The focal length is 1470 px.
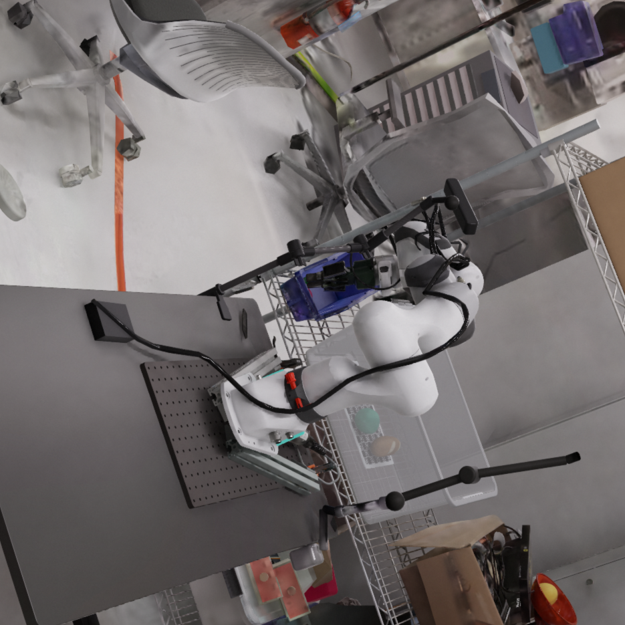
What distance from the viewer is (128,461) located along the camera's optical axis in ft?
9.007

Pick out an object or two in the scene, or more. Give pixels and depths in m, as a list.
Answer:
- red bowl (565,615): 3.783 m

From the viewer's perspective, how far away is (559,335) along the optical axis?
461.6 centimetres

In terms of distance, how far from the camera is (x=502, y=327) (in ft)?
15.407

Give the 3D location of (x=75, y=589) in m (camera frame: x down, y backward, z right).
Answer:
(0.463, -2.442, -0.396)

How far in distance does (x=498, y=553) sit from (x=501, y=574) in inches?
2.31

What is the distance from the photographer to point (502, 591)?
3.745 m

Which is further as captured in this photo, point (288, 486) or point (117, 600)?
point (288, 486)

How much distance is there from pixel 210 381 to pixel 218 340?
164 mm

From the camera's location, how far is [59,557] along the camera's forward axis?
2438 millimetres

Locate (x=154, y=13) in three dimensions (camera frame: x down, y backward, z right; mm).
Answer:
(-893, -4371, -472)

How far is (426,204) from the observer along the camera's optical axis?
3353 millimetres

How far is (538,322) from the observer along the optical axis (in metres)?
4.648

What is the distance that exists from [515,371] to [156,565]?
2207mm

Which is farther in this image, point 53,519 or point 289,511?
point 289,511

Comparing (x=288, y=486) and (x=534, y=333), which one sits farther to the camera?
(x=534, y=333)

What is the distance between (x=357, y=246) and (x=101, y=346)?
0.805m

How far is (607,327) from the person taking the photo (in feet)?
14.944
